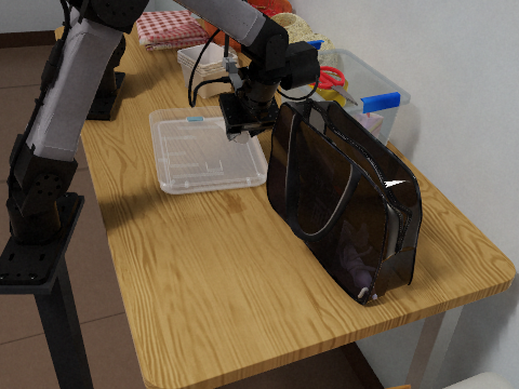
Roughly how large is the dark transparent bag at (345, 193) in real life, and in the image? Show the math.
Actual size ~ 32.3 cm
Edge pixels: (277, 114), (414, 274)
Size in pixels = sqrt((414 - 277)**2 + (274 - 114)**2) = 211 px
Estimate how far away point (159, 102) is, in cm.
122.0
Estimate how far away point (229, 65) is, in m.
1.003
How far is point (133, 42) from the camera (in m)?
1.460
